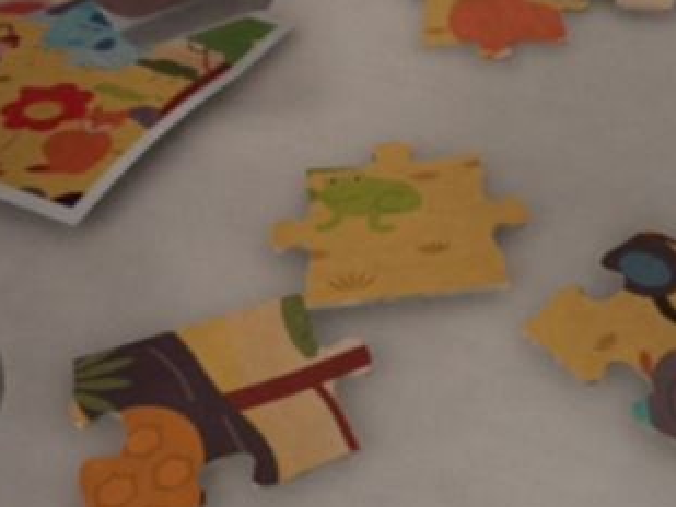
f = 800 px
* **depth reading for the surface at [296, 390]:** 187 millimeters
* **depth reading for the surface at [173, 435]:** 183 millimeters
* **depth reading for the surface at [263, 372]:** 193 millimeters
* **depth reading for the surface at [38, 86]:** 294 millimeters
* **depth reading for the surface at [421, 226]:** 221 millimeters
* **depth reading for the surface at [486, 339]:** 193 millimeters
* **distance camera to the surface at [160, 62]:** 298 millimeters
